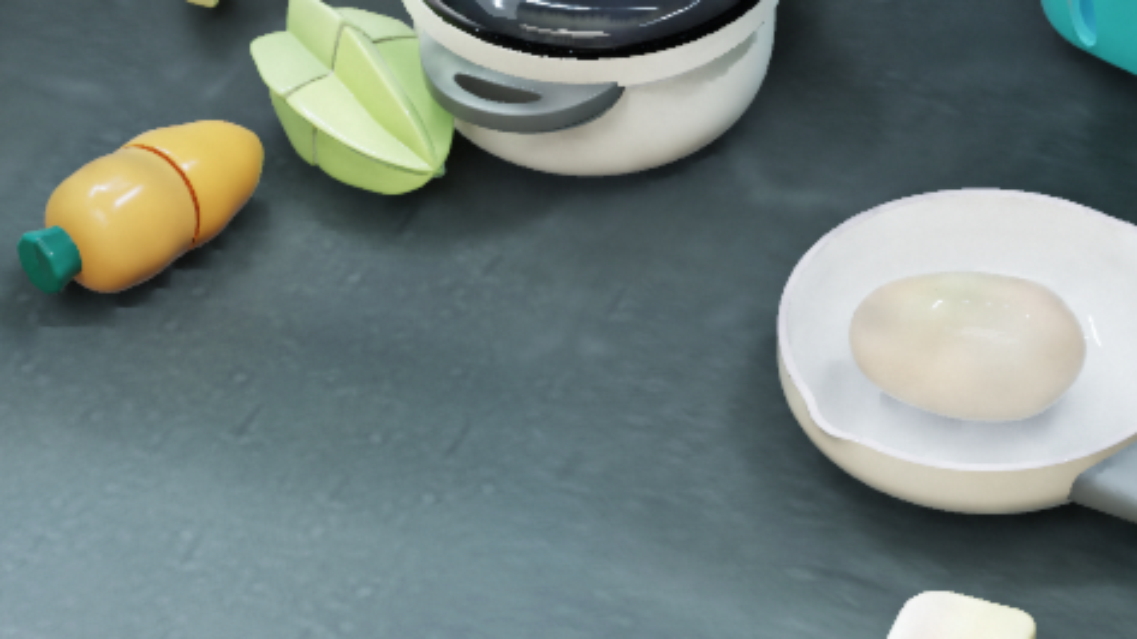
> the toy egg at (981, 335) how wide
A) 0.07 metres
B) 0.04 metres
B
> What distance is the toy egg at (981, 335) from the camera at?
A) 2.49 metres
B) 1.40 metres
B
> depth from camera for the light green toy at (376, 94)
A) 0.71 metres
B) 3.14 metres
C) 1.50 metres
C
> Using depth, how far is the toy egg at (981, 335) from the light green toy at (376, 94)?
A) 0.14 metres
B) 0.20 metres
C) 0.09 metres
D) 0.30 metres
B
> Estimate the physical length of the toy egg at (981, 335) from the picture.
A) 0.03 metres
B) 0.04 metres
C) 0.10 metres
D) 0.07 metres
D
